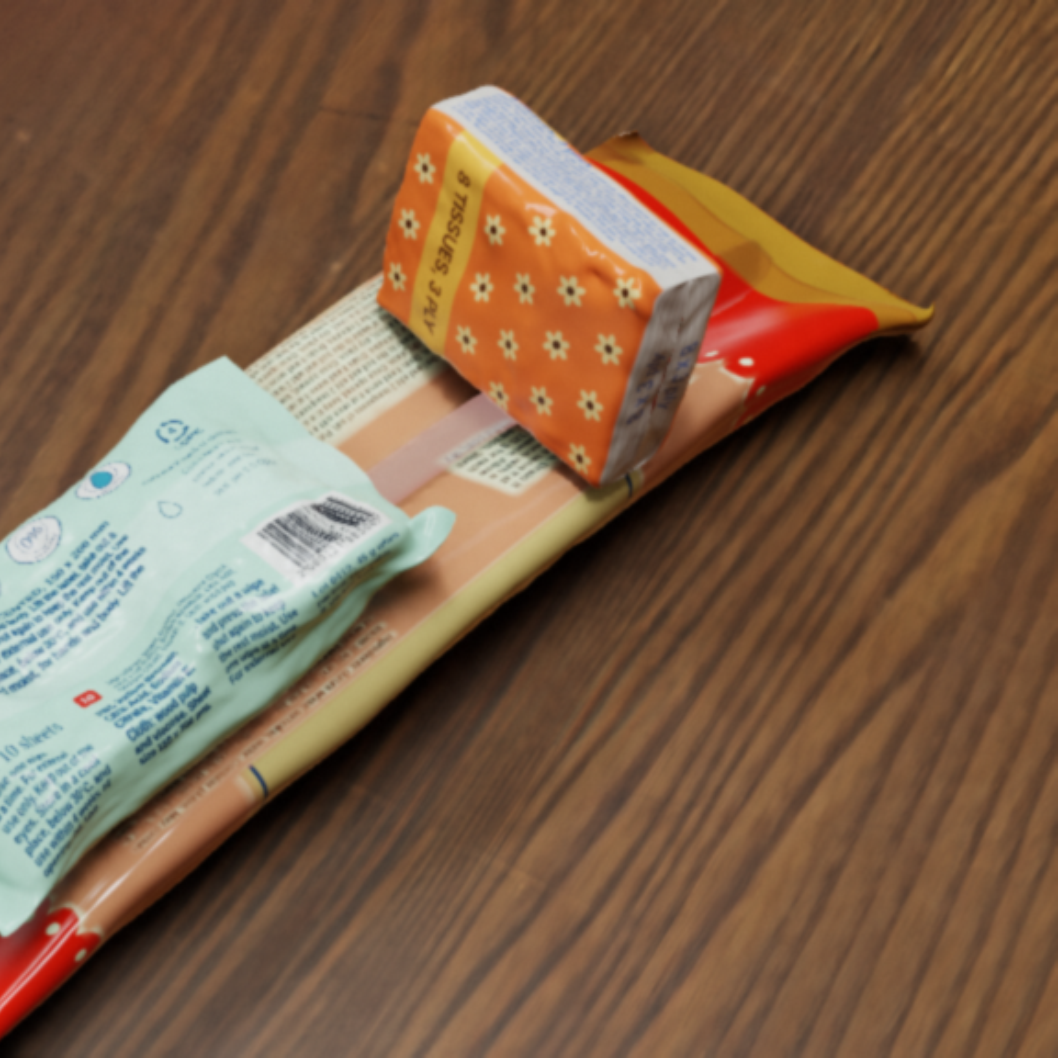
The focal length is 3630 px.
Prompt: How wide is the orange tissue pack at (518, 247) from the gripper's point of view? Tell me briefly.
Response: Roughly 0.054 meters.

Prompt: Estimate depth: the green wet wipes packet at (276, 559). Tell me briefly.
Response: Estimated at 0.705 meters.

